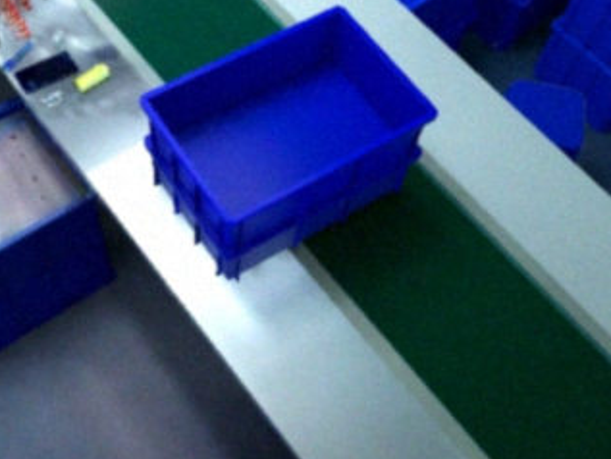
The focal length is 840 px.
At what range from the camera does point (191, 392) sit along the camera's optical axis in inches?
109.80

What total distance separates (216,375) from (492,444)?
1.081m

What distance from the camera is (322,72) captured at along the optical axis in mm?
2327

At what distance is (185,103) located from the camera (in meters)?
2.111

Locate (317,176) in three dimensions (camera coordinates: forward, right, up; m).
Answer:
(1.948, 0.026, 0.122)

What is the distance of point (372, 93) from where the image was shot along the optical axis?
88.65 inches

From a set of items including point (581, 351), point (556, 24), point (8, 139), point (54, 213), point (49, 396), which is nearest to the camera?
point (581, 351)

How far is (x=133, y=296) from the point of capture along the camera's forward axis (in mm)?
2936

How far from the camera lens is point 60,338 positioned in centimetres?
283.1

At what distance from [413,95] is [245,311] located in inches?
26.83

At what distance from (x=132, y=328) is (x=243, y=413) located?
0.486 meters

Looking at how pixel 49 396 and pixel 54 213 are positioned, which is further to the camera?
pixel 49 396

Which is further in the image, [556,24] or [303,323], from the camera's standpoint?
[556,24]

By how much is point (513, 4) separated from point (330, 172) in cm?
182.2

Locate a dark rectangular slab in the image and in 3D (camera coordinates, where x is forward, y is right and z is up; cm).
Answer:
(45, 70), at (243.5, -76.5, 46.8)

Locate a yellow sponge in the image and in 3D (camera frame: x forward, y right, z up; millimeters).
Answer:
(97, 78), at (2438, -610, 444)

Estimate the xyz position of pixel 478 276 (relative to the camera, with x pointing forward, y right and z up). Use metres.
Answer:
(2.259, 0.454, -0.124)

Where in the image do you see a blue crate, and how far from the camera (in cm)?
(334, 93), 229.4 cm

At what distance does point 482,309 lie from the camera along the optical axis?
221.3cm

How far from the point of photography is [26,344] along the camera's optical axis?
9.212ft
